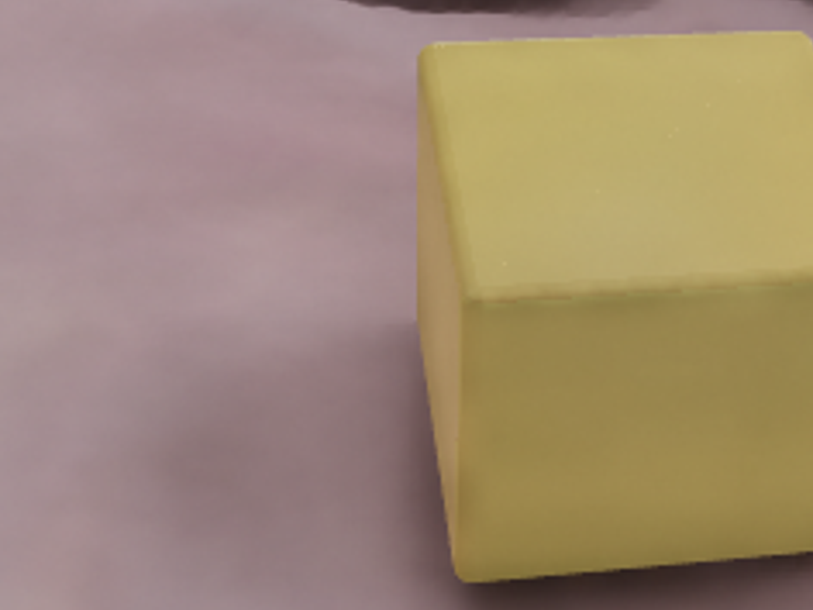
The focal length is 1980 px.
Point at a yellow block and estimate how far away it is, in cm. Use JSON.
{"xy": [742, 305], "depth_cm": 15.2}
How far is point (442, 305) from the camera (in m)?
0.162
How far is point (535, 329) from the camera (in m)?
0.149
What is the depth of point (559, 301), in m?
0.148
